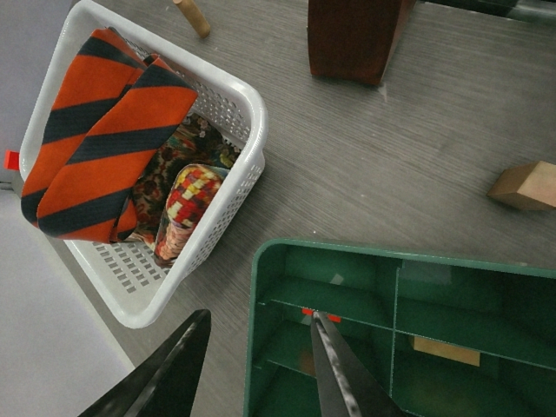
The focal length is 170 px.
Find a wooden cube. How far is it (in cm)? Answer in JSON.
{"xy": [516, 187], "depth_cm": 13.9}
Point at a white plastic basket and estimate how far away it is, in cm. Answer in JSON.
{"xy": [204, 241], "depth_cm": 14.6}
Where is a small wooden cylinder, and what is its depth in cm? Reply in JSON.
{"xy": [190, 8], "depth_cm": 24.2}
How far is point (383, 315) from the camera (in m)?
0.146
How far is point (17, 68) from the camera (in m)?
0.435
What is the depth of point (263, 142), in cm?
13.0
